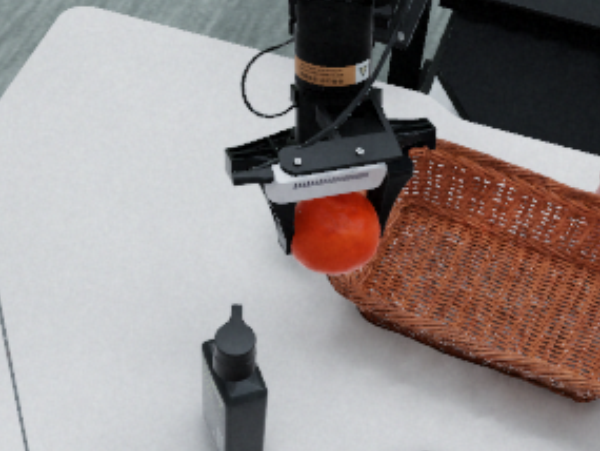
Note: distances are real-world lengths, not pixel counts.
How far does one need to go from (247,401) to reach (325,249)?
131 millimetres

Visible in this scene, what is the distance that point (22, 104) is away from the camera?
125.0 centimetres

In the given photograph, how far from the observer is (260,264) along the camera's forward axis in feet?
3.711

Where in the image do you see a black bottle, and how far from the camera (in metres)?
(243, 401), 0.917 metres

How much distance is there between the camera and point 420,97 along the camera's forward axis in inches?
50.75

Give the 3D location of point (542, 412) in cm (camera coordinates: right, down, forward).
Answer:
(20.5, 15.8, 104.2)

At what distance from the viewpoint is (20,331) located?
106.8cm

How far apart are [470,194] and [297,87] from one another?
0.951ft

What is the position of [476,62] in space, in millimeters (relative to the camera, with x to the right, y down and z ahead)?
(193, -178, 1353)

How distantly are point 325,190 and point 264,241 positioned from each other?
0.288m

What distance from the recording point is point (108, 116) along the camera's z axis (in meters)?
1.245

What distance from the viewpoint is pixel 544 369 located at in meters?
0.990

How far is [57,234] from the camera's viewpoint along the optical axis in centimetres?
114.1

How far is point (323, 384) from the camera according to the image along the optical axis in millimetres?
1049

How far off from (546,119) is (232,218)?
0.364m
